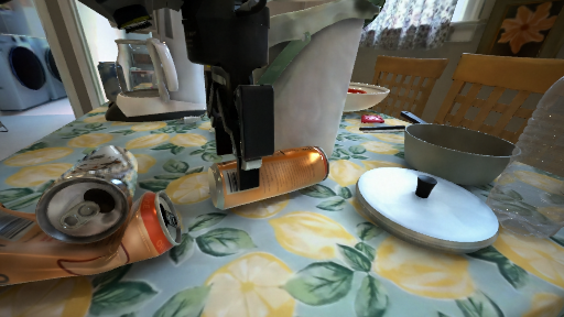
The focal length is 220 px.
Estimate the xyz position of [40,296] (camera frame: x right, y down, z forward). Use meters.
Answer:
(-0.181, 0.104, 0.166)

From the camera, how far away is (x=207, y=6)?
0.164m

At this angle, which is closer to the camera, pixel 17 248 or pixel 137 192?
pixel 17 248

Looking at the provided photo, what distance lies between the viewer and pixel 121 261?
164 mm

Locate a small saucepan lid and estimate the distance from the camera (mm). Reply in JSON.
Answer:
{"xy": [453, 226], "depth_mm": 226}

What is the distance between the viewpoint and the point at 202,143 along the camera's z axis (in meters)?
0.450

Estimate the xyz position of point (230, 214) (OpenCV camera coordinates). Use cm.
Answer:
(-6.0, 6.5, 25.9)

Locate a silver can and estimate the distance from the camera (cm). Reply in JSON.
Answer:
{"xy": [99, 181], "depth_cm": 17.3}

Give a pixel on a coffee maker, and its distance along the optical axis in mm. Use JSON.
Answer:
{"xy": [139, 72], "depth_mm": 531}

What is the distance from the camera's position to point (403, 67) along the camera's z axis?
3.919 feet

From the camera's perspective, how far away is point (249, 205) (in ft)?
0.902

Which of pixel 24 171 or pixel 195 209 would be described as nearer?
pixel 195 209

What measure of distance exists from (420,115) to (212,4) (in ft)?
3.912

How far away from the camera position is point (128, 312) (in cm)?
15.9

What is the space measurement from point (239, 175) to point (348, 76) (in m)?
0.237

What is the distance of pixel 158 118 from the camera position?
1.859 ft

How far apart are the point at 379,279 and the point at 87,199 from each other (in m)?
0.245

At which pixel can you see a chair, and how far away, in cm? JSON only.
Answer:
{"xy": [435, 67], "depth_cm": 101.8}

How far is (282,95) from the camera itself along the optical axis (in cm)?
32.6

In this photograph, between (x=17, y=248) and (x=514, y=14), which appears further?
(x=514, y=14)

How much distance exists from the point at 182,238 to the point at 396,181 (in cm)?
27.3
